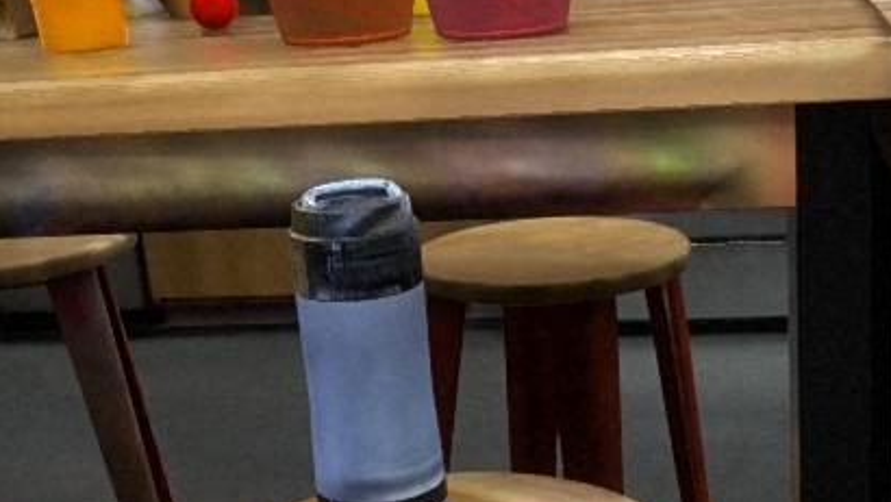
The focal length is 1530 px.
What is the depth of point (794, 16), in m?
1.124
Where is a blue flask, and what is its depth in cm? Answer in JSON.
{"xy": [374, 370], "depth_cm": 82.2}
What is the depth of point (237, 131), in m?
1.058
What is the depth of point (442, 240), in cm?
190.1
